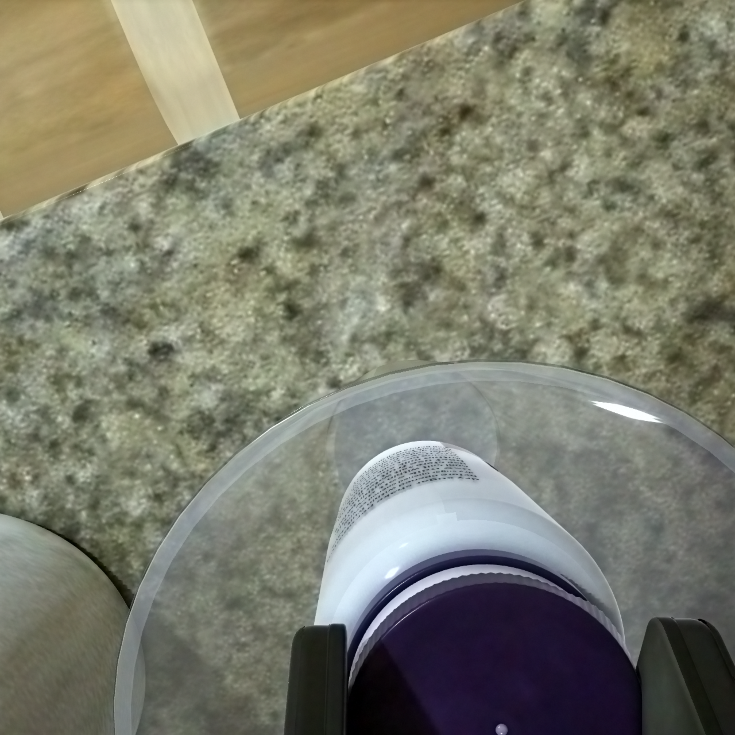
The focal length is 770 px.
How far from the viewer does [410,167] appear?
28.7cm

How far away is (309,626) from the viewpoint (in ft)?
0.301

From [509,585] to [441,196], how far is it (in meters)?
0.212

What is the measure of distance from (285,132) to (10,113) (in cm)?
17.4

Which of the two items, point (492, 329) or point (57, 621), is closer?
point (57, 621)

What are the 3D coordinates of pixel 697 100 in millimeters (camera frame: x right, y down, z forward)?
(122, -99, 284)

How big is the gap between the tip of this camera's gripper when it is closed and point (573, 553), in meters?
0.025

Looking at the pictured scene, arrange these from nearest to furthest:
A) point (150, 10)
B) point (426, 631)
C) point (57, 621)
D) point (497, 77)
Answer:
point (426, 631) < point (57, 621) < point (497, 77) < point (150, 10)

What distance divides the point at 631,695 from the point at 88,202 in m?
0.257

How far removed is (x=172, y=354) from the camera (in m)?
0.296

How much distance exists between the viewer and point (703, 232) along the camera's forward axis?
0.951ft

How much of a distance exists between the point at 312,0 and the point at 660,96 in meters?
0.177

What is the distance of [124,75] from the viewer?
1.224 ft

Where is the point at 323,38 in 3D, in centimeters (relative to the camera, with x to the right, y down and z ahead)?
(-2.1, -15.9, 37.1)

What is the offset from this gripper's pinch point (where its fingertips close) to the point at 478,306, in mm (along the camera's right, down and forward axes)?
(26, -61, 194)

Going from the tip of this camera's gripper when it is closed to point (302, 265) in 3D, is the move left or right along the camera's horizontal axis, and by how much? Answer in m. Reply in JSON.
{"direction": "left", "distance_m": 0.041}

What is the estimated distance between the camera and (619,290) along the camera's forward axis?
0.961 feet

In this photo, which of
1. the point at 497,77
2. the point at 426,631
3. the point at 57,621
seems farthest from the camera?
the point at 497,77

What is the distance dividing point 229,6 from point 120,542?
0.253m

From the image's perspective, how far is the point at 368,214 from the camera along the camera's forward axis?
0.948ft

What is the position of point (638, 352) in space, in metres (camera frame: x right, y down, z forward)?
(0.105, -0.006, 0.296)

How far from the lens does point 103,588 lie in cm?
29.6

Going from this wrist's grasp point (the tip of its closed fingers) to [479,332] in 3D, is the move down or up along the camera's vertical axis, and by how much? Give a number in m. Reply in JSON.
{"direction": "up", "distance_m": 0.052}

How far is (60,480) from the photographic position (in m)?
0.303

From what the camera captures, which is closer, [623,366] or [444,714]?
[444,714]

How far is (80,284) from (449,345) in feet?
0.468

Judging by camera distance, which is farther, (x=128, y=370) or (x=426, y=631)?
(x=128, y=370)
